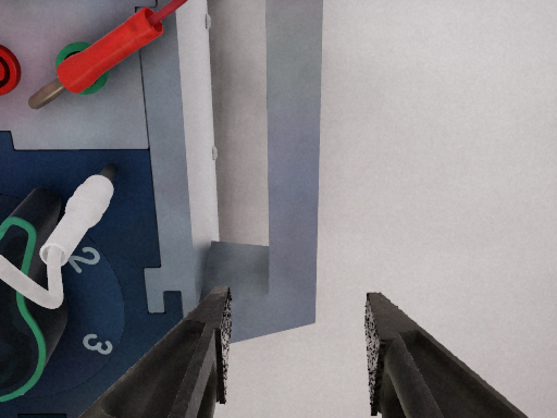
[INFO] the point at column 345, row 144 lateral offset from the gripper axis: right: 0.023 meters
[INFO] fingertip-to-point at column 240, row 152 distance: 0.108 meters
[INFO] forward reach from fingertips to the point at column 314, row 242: 0.027 meters
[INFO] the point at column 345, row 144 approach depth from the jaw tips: 0.107 meters
